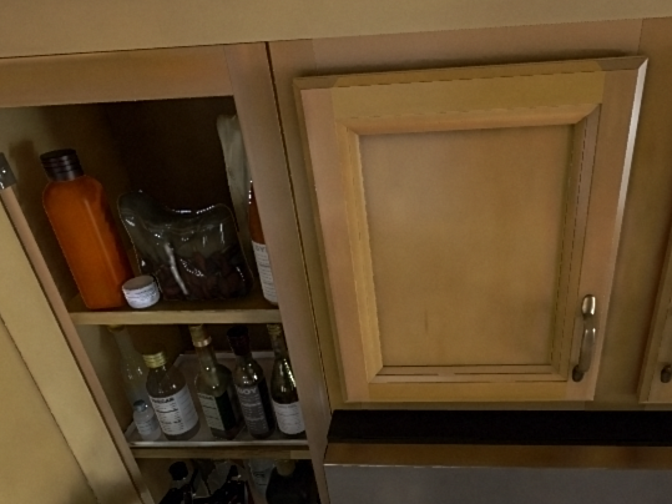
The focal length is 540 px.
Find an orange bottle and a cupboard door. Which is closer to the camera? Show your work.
Orange bottle: pixel (82, 202), depth ≈ 65.6 cm
Cupboard door: pixel (413, 192), depth ≈ 56.4 cm
Compare the depths: 56.4 < 65.6
Closer to the camera: cupboard door
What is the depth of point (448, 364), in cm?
68.1
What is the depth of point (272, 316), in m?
0.709
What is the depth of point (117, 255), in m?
0.717
